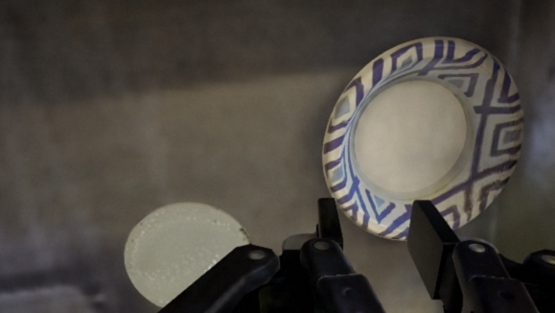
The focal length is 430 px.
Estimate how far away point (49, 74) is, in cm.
30.2
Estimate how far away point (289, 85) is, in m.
0.322
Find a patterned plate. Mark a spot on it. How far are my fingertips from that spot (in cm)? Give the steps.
Where the fingertips would meet: pixel (370, 221), depth ≈ 17.0 cm
Patterned plate: pixel (443, 100), depth ≈ 33.6 cm
Forward = object depth − fingertip depth = 33.6 − 17.0 = 16.6 cm
Right of the fingertips ≈ 8.4 cm
Down from the fingertips ≈ -9.1 cm
Total distance = √(forward² + right² + down²) = √(16.6² + 8.4² + (-9.1)²) = 20.7 cm
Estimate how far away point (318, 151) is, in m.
0.345
